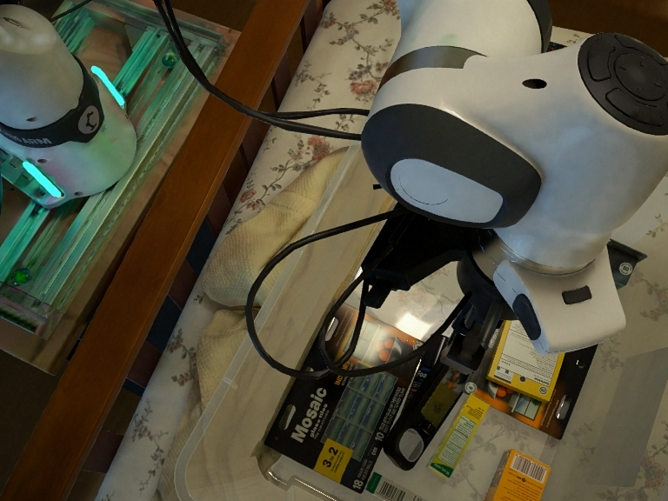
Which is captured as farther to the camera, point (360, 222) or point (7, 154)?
point (7, 154)

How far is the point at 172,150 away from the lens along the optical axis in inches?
37.05

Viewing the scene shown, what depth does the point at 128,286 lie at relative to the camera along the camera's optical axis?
785 mm

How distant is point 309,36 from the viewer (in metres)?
1.070

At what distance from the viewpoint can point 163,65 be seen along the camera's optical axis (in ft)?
3.134

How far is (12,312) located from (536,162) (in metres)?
0.686

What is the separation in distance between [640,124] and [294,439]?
585mm

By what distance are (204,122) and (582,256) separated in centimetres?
55.9

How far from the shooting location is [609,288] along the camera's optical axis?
1.519 ft

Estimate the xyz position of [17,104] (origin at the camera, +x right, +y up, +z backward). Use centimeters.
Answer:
(-33.2, 15.3, -71.1)

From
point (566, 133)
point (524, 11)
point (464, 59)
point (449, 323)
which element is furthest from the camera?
point (449, 323)

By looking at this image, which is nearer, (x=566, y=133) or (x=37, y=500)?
(x=566, y=133)

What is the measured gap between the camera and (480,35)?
0.405 metres

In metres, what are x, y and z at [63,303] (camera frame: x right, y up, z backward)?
(-0.340, -0.067, -0.852)

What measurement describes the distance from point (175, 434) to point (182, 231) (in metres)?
0.246

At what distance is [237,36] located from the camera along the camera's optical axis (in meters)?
1.007

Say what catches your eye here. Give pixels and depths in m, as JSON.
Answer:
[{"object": "slim yellow green box", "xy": [437, 462], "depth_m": 0.784}]

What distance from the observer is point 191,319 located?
896 mm
